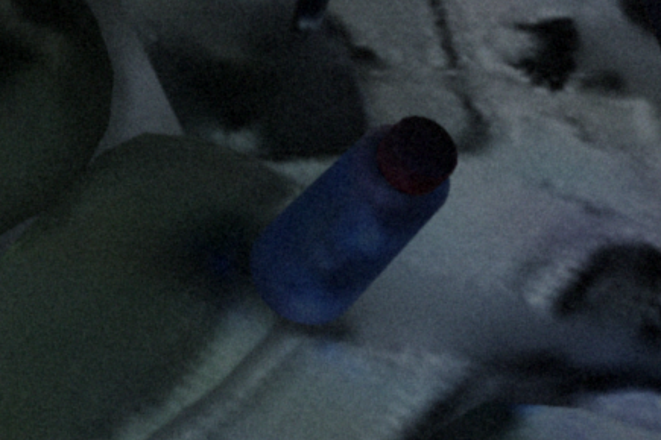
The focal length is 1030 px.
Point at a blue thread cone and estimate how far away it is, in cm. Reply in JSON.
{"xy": [344, 207], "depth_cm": 37.2}
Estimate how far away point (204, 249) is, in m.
0.44
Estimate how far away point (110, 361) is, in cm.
40.9
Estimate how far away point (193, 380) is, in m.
0.42
